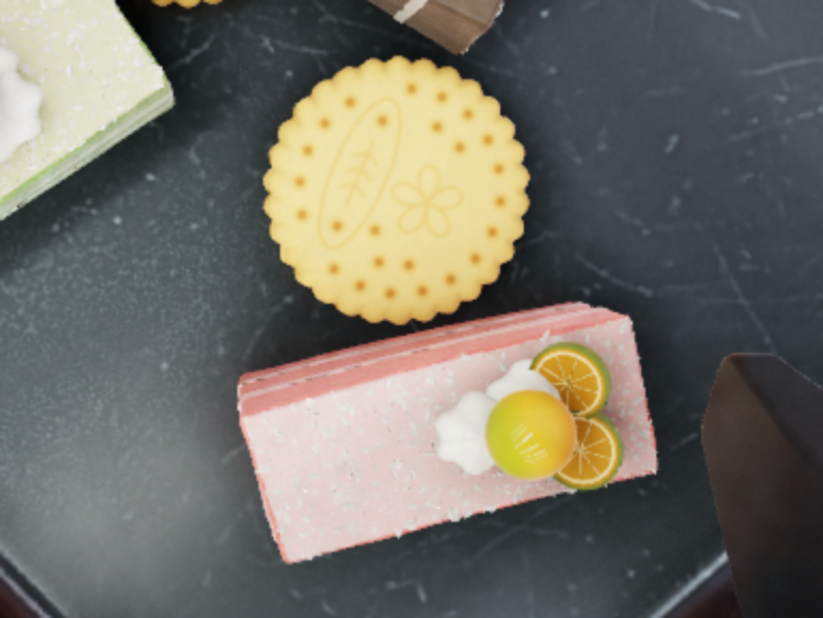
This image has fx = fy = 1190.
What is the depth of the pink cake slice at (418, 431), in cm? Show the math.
Real size ≈ 6.6 cm
Endpoints: (254, 472), (641, 377)
Apparent size = sqrt((641 - 254)^2 + (472 - 377)^2) = 398 px
Distance from the camera = focal length * real size / apparent size = 1190 * 6.6 / 398 = 19.7 cm
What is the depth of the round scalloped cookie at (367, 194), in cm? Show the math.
Real size ≈ 4.8 cm
Endpoints: (265, 211), (525, 170)
Apparent size = sqrt((525 - 265)^2 + (211 - 170)^2) = 263 px
Distance from the camera = focal length * real size / apparent size = 1190 * 4.8 / 263 = 21.7 cm
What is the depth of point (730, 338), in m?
0.232
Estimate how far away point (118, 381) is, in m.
0.222
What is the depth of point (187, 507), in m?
0.225
